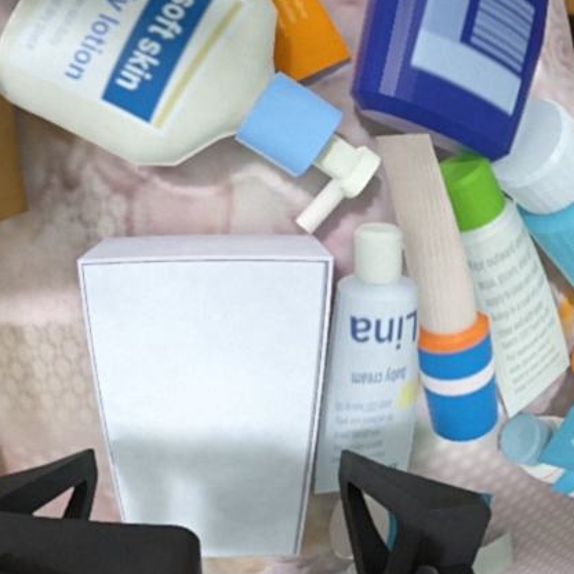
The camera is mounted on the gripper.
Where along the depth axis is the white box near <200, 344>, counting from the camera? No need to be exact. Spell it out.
Sixteen centimetres.
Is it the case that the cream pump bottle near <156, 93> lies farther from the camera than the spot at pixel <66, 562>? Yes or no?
Yes.
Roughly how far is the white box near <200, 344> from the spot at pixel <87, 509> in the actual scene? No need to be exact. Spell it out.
Eight centimetres.
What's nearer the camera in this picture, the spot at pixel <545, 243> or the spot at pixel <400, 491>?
The spot at pixel <400, 491>.
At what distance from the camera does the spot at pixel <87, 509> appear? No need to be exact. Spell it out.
Fourteen centimetres.
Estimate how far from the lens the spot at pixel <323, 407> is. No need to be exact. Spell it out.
Twenty-one centimetres.
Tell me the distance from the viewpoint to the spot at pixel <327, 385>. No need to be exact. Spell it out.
Twenty centimetres.
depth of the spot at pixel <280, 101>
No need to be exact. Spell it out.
Fifteen centimetres.
